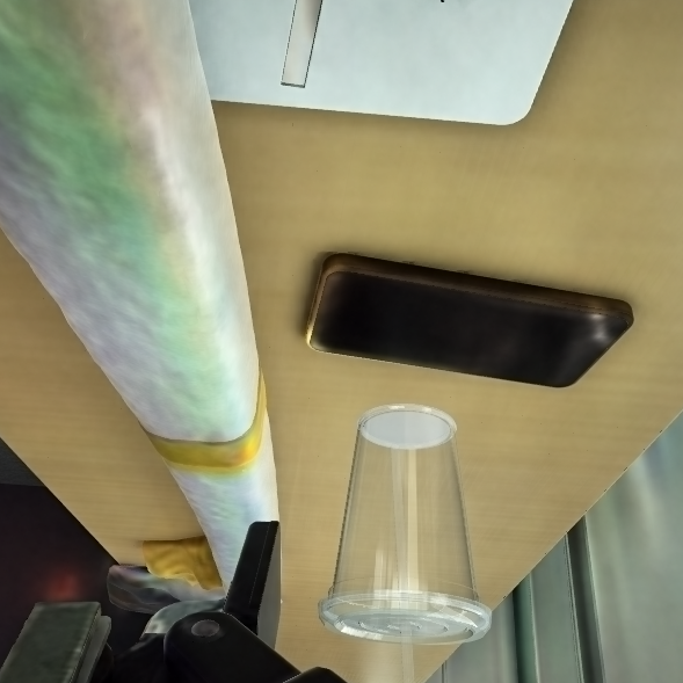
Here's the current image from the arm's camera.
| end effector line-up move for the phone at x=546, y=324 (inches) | right by 2.5, up by 0.7 |
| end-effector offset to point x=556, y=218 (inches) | right by 2.1, up by 2.7, forward by 5.6 |
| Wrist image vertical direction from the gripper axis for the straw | down |
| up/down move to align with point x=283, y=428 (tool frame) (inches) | down by 3.0 |
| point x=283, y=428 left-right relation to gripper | left |
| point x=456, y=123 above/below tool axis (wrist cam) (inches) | up by 4.1 |
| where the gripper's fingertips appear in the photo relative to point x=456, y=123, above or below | below |
